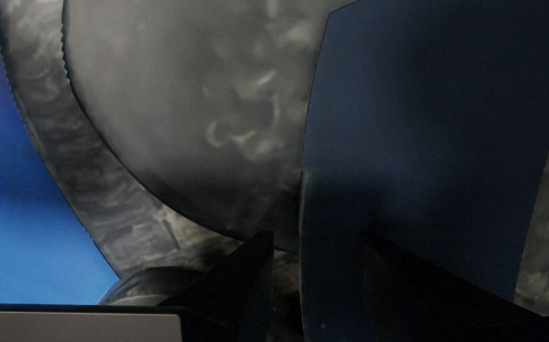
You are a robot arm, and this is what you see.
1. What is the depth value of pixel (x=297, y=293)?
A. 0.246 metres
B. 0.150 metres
B. 0.150 metres
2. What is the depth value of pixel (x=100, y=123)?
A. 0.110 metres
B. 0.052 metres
A. 0.110 metres
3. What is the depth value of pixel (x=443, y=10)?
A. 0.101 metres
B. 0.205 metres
A. 0.101 metres
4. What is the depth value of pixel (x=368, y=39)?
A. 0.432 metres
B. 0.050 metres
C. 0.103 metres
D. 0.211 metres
C. 0.103 metres
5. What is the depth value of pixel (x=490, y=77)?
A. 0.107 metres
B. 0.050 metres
A. 0.107 metres
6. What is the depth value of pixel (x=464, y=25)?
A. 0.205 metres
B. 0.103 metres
B. 0.103 metres
